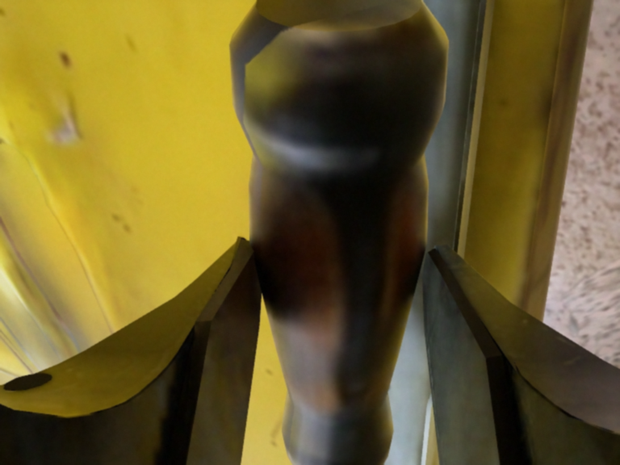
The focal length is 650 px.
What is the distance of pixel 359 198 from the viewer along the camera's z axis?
0.12 metres

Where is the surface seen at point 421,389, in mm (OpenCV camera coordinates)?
(35, 50, 207)

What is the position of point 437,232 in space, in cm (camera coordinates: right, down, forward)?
(3.4, 0.0, 17.6)

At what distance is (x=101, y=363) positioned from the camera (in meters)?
0.08

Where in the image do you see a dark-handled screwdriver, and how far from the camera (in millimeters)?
(353, 273), 123 millimeters

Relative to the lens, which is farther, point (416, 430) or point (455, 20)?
point (416, 430)

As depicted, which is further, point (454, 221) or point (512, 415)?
point (454, 221)

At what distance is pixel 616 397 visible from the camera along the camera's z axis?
70 mm

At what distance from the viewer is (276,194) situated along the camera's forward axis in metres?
0.12

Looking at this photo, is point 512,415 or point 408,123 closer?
point 512,415

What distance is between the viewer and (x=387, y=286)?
5.03 inches

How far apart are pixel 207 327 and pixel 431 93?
5.2 cm

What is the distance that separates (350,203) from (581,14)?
8.1 cm

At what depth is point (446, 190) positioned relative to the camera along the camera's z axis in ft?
0.55

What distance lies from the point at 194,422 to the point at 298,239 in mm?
45

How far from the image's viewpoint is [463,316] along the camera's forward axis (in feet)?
0.33

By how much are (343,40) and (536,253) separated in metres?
0.10

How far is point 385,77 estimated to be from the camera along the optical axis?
10.0 cm
